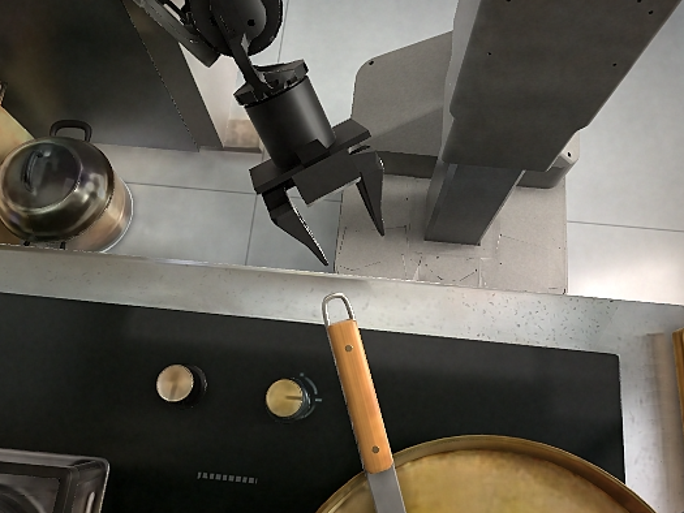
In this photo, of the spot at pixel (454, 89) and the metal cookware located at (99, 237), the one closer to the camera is the spot at pixel (454, 89).
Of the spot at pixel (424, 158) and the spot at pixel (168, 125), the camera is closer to the spot at pixel (424, 158).
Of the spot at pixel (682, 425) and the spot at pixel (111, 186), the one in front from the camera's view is the spot at pixel (682, 425).
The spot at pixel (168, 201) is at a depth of 1.49 meters.
